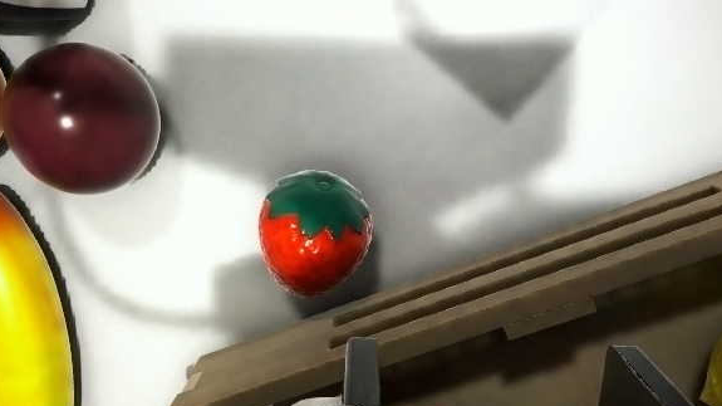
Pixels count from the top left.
For this photo, is the dark red plum toy seen at <49, 107> or the yellow banana toy seen at <37, 329> closer to the camera?

the dark red plum toy

gripper aperture needed for the small red strawberry toy seen at <308, 233>?

about 1.7 inches

Taking depth into account, what's the distance between the dark red plum toy seen at <49, 107> and the small red strawberry toy seen at <308, 233>?

about 3.7 inches

What's the depth to the small red strawberry toy seen at <308, 233>?

about 9.1 inches

